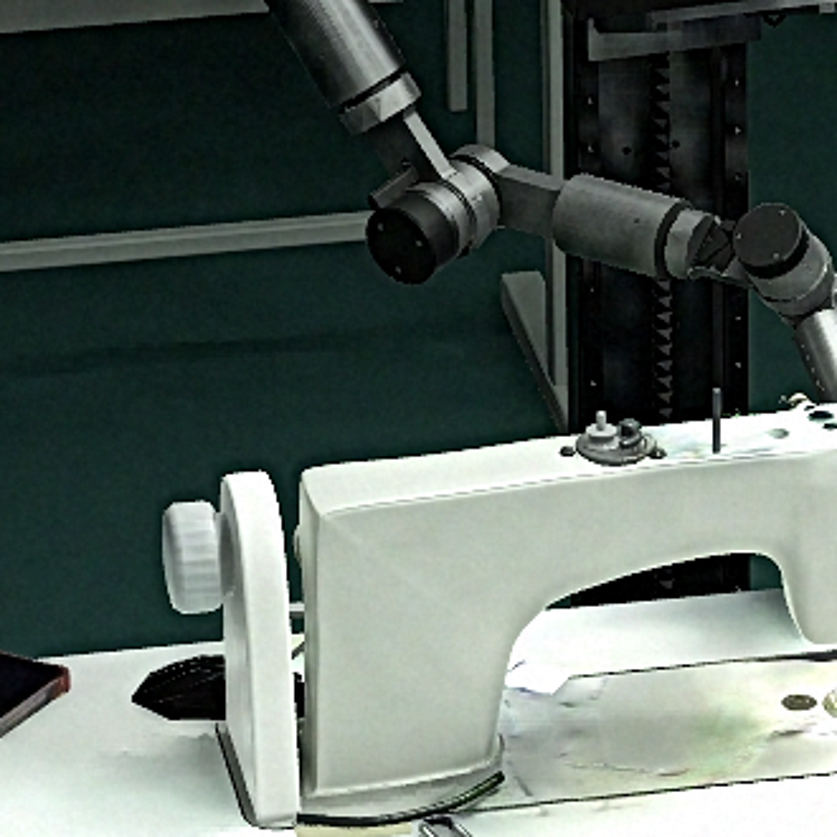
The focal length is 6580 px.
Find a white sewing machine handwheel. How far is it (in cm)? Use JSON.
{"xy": [204, 564], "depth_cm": 437.9}
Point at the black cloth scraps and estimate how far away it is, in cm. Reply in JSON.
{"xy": [201, 675], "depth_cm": 458.1}
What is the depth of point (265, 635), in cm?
437.5
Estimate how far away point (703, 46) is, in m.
5.071
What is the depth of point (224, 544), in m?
4.390
